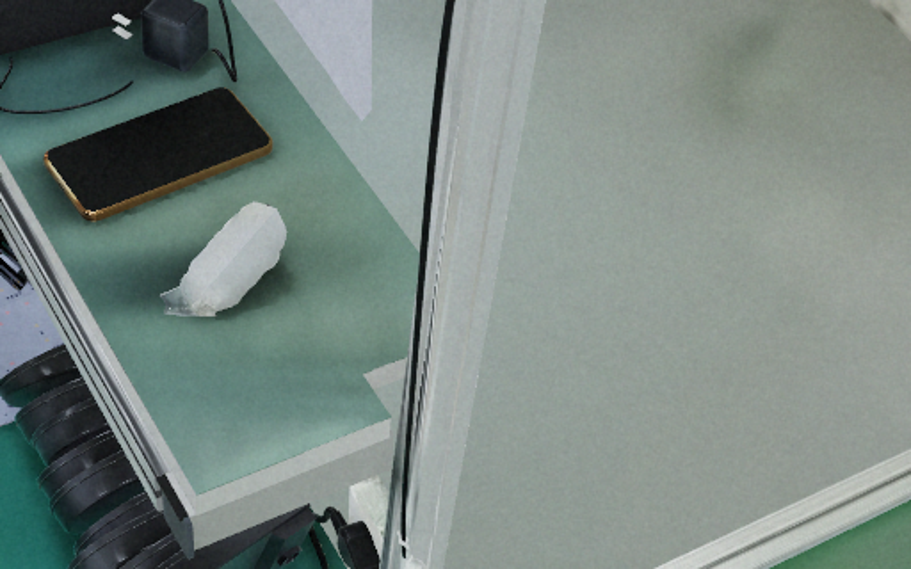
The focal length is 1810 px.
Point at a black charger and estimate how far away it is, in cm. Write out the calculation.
Position in the image: (187, 29)
Edges: (142, 36), (208, 36)
Apparent size = 208 − 142 = 66 px
True size ≈ 4.9 cm
Depth = focal length × true size ÷ apparent size = 1810 × 4.9 ÷ 66 = 134.4 cm
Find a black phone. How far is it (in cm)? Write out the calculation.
Position in the image: (212, 130)
Edges: (60, 189), (254, 118)
Apparent size = √((254 − 60)² + (189 − 118)²) = 207 px
True size ≈ 15.2 cm
Depth = focal length × true size ÷ apparent size = 1810 × 15.2 ÷ 207 = 132.9 cm
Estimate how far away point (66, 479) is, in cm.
143.2
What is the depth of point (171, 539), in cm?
136.4
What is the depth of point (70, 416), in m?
1.45
